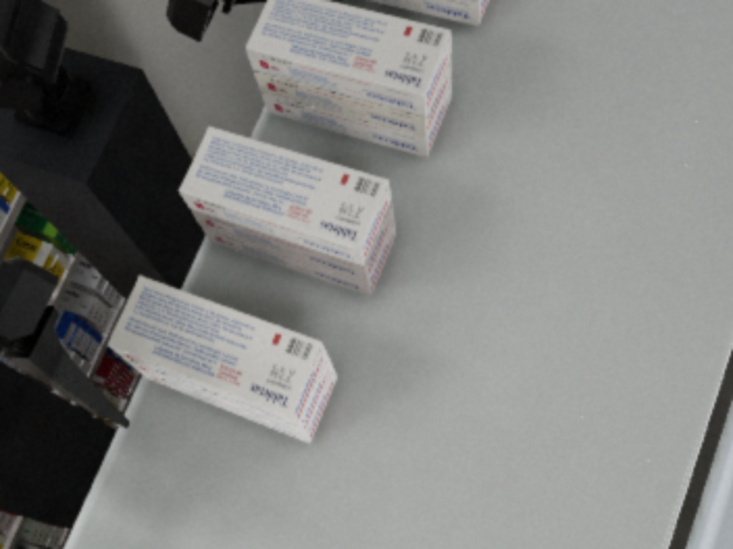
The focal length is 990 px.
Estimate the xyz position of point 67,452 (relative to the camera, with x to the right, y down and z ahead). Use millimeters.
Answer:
(-359, 215, 1149)

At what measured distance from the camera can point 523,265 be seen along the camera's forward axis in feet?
1.953

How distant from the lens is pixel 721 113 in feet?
2.025

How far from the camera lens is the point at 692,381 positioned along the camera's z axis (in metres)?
0.566

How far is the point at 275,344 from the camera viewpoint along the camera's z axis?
1.669ft

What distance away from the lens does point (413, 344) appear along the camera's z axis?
1.917 feet

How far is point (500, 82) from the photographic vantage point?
0.636m

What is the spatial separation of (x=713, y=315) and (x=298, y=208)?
0.234 meters

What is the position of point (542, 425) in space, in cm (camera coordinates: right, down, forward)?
(9.4, 8.3, 56.4)

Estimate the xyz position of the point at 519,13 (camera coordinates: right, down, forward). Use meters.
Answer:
(0.094, -0.165, 0.651)

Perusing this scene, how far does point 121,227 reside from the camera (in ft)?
3.601

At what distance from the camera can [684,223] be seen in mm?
597

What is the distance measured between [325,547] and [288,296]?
0.149 metres

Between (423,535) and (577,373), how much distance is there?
0.406 feet

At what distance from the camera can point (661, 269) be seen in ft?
1.931
